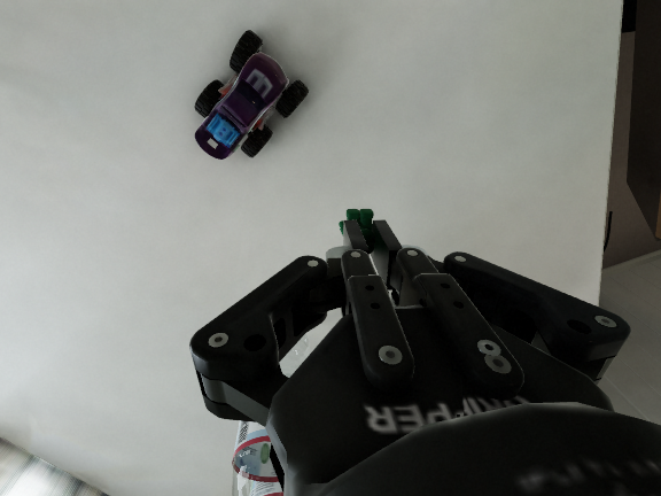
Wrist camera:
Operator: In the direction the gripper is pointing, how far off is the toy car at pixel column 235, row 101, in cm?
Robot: 6.4 centimetres along the approach axis.
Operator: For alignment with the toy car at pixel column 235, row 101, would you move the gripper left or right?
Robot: Hmm, left.
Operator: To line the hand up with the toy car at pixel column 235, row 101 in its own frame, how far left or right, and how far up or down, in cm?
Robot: The gripper should go 7.3 centimetres to the left and 6.6 centimetres up.
